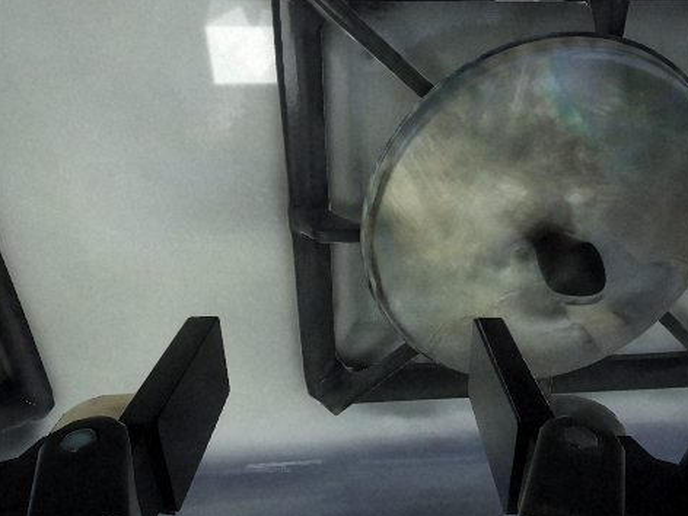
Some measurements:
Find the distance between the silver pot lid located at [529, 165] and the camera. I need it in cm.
Estimated at 19.7 cm.

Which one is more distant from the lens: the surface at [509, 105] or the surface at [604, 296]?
The surface at [604, 296] is deeper.

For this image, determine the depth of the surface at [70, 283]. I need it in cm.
Estimated at 26.9 cm.

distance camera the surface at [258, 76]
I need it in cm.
That's 22.9 cm.

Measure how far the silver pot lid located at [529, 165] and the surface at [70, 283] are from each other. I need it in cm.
It comes to 22.7 cm.

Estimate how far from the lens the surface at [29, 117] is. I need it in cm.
23.5 cm, roughly.

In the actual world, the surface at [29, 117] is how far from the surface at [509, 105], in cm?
Close to 20.2 cm.

